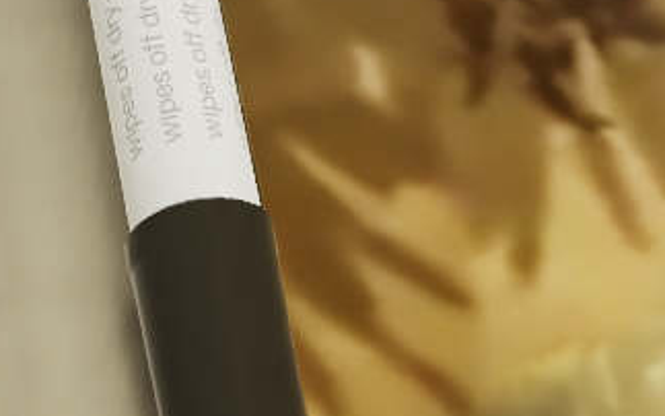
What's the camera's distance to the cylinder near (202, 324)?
roughly 0.33 meters

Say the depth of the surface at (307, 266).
roughly 1.27 meters

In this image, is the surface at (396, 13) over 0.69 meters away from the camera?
yes

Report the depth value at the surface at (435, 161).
roughly 1.30 meters

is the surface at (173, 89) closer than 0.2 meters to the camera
no

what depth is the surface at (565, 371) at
roughly 1.25 meters

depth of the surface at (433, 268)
roughly 1.27 meters

